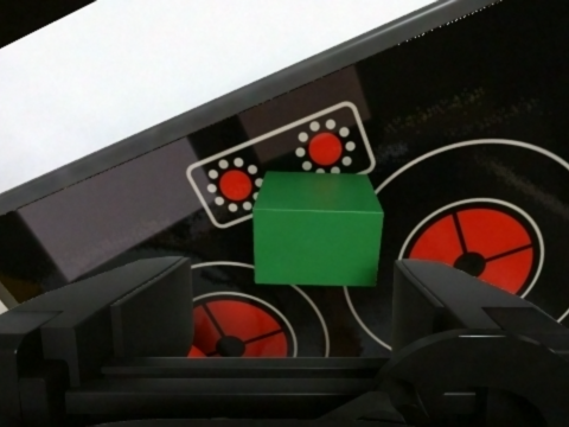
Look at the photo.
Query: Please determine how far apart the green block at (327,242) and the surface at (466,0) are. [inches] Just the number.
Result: 3.5
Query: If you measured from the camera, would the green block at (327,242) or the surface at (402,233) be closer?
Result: green block at (327,242)
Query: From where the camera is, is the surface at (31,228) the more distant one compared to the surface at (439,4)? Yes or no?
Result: yes
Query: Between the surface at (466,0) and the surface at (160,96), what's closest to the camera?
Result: surface at (466,0)
